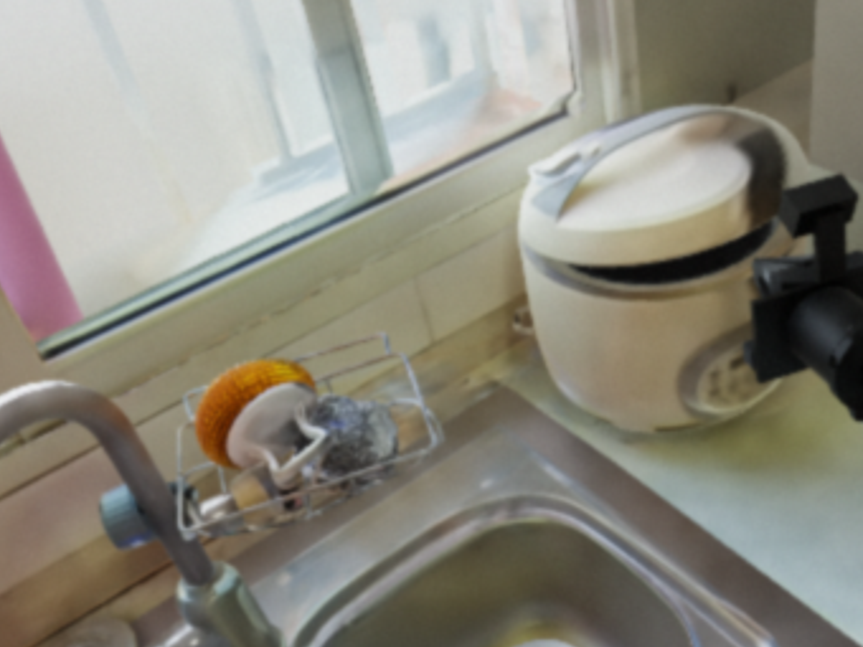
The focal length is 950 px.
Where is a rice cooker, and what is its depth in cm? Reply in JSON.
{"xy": [699, 336], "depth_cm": 79.2}
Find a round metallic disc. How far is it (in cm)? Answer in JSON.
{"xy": [100, 645], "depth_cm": 77.8}
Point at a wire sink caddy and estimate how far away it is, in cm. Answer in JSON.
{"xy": [184, 496], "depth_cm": 65.1}
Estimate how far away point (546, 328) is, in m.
0.86
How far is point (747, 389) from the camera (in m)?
0.84
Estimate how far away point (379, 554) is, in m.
0.83
